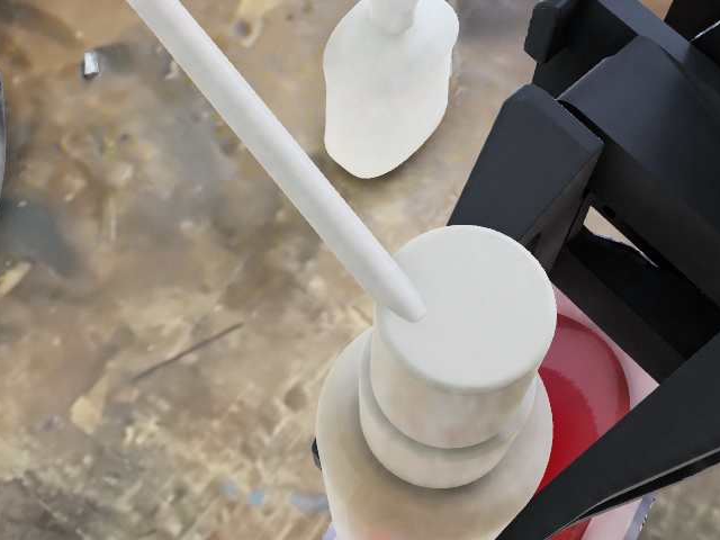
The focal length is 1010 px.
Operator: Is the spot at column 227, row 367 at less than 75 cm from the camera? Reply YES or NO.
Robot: YES
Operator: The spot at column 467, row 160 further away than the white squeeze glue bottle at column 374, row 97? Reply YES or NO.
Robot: YES
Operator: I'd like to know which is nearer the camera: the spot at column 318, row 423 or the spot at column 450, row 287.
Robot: the spot at column 450, row 287
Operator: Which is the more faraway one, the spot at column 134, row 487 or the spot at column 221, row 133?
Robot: the spot at column 221, row 133
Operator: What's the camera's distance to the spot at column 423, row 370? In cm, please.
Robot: about 9.2 cm
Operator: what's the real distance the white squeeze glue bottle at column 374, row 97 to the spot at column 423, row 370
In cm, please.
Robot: about 20.9 cm
